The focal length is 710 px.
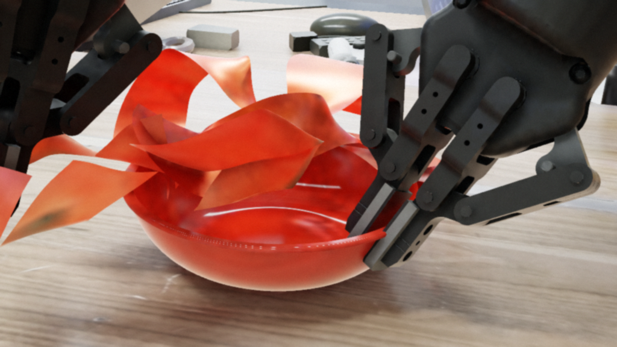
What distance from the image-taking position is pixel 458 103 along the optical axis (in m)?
0.316

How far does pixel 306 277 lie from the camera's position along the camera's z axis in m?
0.326

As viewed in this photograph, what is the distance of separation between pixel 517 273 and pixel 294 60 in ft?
0.699

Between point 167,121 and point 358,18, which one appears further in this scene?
point 358,18

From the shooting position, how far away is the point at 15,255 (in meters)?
0.387

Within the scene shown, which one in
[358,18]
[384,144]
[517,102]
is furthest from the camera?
[358,18]

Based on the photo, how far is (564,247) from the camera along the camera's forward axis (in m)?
0.418

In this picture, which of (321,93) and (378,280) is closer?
(378,280)

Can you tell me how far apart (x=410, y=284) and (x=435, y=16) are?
0.456 ft

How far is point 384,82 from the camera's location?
33.3 centimetres

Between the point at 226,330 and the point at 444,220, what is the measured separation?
0.578 ft

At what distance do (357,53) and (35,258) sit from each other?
0.611 metres

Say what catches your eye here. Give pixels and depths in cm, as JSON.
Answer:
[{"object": "red ribbon", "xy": [246, 148], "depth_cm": 32.3}, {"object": "grey block", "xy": [208, 35], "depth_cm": 103.0}, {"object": "black adapter", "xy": [297, 44], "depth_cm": 103.4}]

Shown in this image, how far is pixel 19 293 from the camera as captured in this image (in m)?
0.352

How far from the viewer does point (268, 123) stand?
1.051 ft

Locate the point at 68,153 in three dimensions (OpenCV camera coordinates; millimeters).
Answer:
(-127, -11, 374)

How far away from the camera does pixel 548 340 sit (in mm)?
331

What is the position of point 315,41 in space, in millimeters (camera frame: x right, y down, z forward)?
(10, -192, 1027)
